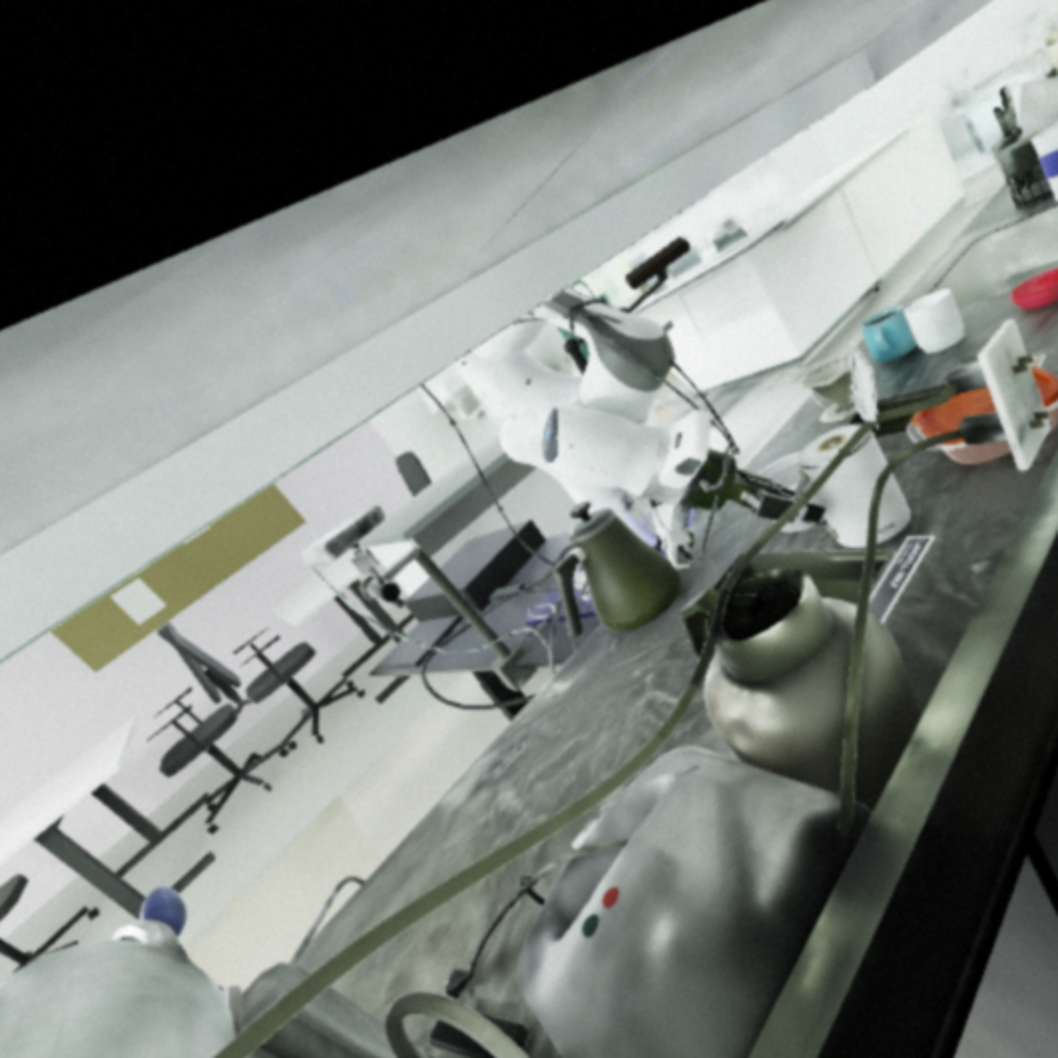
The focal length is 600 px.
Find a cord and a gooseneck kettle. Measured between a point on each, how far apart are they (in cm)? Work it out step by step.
Cord: at (437, 897), depth ~ 25.8 cm
Gooseneck kettle: at (620, 582), depth ~ 89.1 cm
Difference across the image ~ 14.0 cm
Depth difference = 89.1 - 25.8 = 63.3 cm
Straight-line distance = sqrt(difference across the image**2 + depth difference**2) = sqrt(14.0**2 + 63.3**2) = 64.8 cm
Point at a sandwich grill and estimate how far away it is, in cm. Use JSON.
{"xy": [644, 985], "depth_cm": 35.7}
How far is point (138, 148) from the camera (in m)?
0.15
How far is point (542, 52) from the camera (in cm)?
22.1
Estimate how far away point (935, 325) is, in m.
1.10
